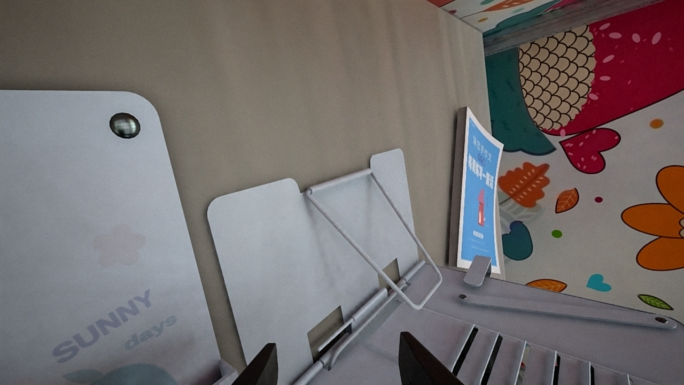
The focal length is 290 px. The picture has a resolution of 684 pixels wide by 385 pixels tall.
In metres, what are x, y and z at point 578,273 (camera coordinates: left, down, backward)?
(-0.488, 0.167, -0.599)

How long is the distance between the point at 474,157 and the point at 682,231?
1.311 feet

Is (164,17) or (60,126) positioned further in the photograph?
(164,17)

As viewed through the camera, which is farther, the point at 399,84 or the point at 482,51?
the point at 482,51

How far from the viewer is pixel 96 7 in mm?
117

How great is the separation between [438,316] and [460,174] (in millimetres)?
225

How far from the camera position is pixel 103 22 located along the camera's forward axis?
0.119 meters

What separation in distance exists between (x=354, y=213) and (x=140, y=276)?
15.2cm

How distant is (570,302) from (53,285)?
0.309 m

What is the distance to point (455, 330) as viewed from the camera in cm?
21.0

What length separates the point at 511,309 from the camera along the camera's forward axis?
0.226 m

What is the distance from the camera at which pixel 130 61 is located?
125 mm

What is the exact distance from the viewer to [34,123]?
0.289 ft

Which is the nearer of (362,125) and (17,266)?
(17,266)

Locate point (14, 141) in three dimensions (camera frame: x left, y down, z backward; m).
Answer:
(0.096, -0.015, -0.085)

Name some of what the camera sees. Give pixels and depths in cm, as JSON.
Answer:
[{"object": "blue book", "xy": [482, 190], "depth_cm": 45.8}]

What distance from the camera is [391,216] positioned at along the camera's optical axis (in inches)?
11.01

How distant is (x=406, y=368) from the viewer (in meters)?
0.092
